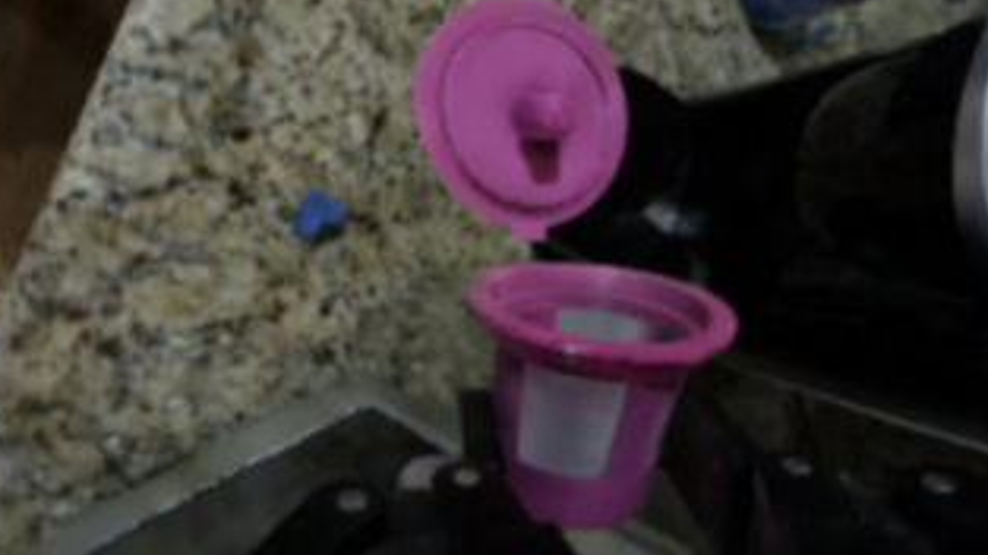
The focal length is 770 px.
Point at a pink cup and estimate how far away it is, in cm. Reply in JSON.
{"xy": [591, 430], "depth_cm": 14.4}
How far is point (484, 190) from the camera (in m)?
0.17
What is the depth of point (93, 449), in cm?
41.6
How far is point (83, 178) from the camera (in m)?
0.39
